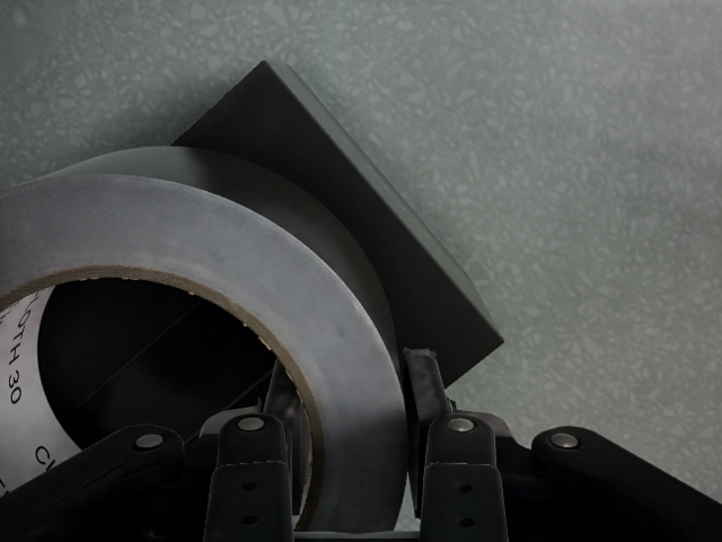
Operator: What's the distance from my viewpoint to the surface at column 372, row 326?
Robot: 0.155 m
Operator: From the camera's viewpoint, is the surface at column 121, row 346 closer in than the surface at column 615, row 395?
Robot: Yep
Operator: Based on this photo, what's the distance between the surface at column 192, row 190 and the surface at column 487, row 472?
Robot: 0.074 m
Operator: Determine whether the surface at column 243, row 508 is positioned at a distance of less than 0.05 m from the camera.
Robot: Nope
